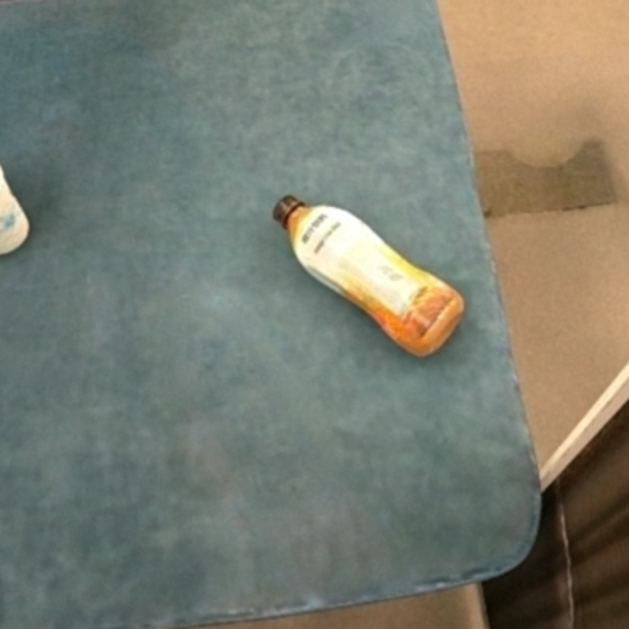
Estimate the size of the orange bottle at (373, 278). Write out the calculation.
Physical span ≈ 18.7 cm
Endpoints: (288, 214), (449, 334)
Span in pixels = √((449 - 288)² + (334 - 214)²) = 201 px
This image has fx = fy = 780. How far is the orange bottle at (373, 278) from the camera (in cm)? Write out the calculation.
Depth = focal length · physical span / span in pixels = 780 · 18.7 / 201 = 72.6 cm
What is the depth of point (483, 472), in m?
0.667
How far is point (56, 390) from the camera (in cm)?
69.9
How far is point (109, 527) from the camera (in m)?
0.643
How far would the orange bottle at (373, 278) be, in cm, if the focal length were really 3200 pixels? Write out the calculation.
Depth = focal length · physical span / span in pixels = 3200 · 18.7 / 201 = 297.7 cm
